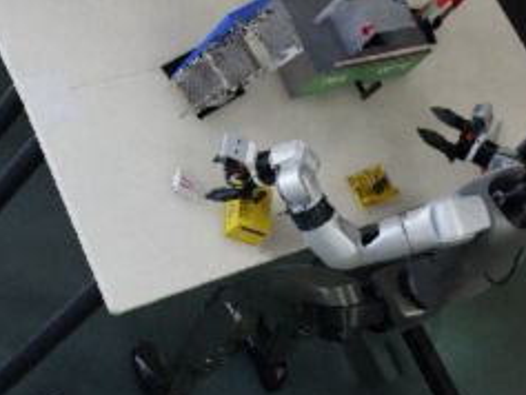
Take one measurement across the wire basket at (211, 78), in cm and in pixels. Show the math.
Real size ≈ 24.1 cm
Edges: (179, 99), (288, 24)
Apparent size = √((288 − 179)² + (99 − 24)²) = 132 px
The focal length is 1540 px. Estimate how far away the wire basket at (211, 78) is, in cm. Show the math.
Depth = focal length × real size / apparent size = 1540 × 24.1 / 132 = 281.2 cm
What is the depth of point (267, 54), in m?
2.948
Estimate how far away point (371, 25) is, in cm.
285.5
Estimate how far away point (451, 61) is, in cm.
318.2
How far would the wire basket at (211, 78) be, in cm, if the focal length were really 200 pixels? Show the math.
Depth = focal length × real size / apparent size = 200 × 24.1 / 132 = 36.5 cm
